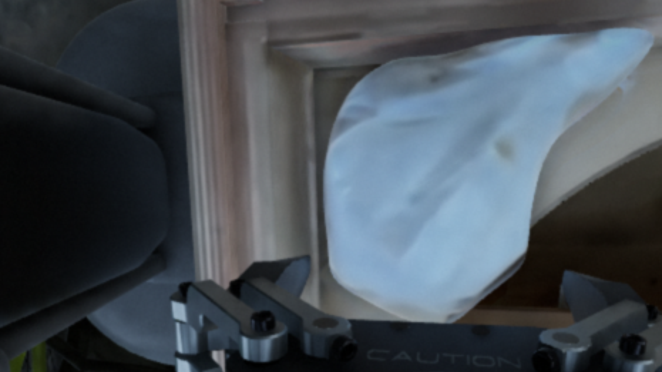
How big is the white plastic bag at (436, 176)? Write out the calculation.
Actual size ~ 13.6 cm
Endpoints: (363, 299), (519, 37)
Size in pixels = sqrt((519 - 363)**2 + (299 - 37)**2) = 305 px
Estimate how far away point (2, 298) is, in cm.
31.0
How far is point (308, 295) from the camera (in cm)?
30.4
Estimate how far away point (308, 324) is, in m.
0.124
